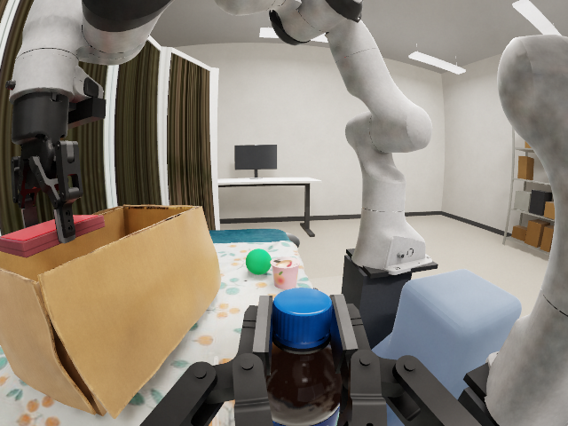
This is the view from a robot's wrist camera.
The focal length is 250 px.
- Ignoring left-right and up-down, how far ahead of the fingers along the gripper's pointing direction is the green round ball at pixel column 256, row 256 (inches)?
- 14.0 inches
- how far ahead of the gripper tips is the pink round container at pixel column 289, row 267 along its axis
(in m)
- 0.297 metres
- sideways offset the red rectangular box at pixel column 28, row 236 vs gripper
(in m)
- Left by 0.266 metres
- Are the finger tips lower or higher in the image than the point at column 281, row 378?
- Higher
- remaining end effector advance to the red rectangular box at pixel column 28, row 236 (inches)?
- 1.7 inches
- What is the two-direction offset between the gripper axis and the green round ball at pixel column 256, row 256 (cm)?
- Left by 7.0 centimetres, down by 21.9 centimetres
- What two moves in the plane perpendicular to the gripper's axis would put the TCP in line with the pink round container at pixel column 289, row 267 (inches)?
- Right by 0.1 inches, down by 8.0 inches
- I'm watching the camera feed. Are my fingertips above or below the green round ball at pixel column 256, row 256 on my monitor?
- Below
